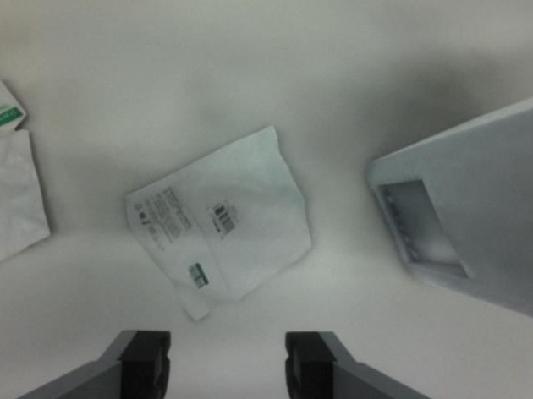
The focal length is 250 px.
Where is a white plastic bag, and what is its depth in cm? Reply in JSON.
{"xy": [231, 222], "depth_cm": 27.6}
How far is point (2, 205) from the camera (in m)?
0.258
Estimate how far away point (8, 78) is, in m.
0.286
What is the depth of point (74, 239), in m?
0.272
